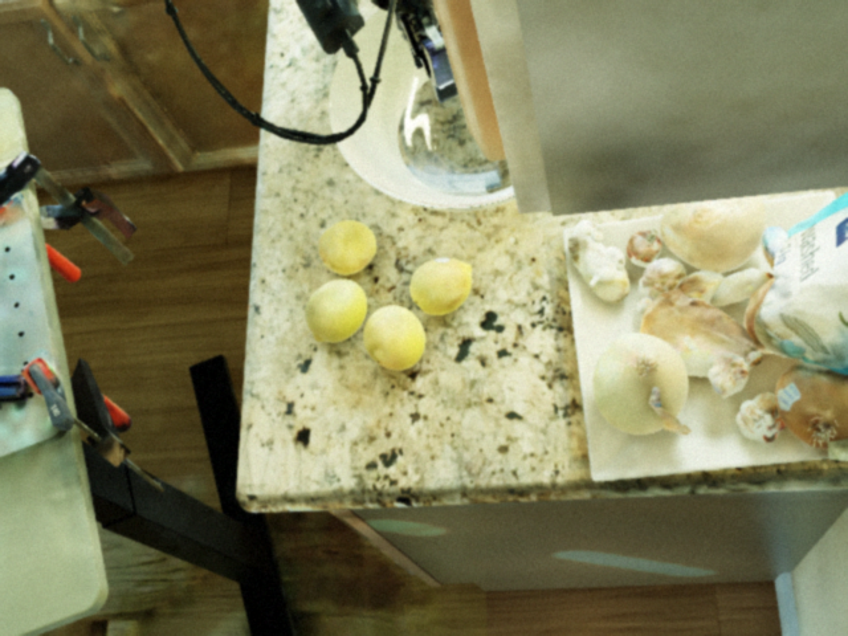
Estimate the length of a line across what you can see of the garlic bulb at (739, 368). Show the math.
Actual span ≈ 5.2 cm
Edges: (711, 382), (763, 357)
Span in pixels = √((763 − 711)² + (382 − 357)²) = 58 px
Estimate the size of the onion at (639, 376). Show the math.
Actual span ≈ 9.4 cm
Edges: (636, 332), (643, 434)
Span in pixels = √((643 − 636)² + (434 − 332)²) = 102 px
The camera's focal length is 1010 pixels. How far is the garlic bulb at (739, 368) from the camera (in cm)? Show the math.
Depth = focal length × actual span ÷ span in pixels = 1010 × 5.2 ÷ 58 = 90.6 cm
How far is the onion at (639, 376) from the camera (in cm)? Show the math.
Depth = focal length × actual span ÷ span in pixels = 1010 × 9.4 ÷ 102 = 93.1 cm
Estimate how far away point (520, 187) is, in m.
0.53
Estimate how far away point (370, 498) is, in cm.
100.8
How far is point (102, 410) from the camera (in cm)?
115.6
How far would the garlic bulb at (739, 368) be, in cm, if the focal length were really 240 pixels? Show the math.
Depth = focal length × actual span ÷ span in pixels = 240 × 5.2 ÷ 58 = 21.5 cm
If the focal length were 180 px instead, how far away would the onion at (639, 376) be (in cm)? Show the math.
Depth = focal length × actual span ÷ span in pixels = 180 × 9.4 ÷ 102 = 16.6 cm
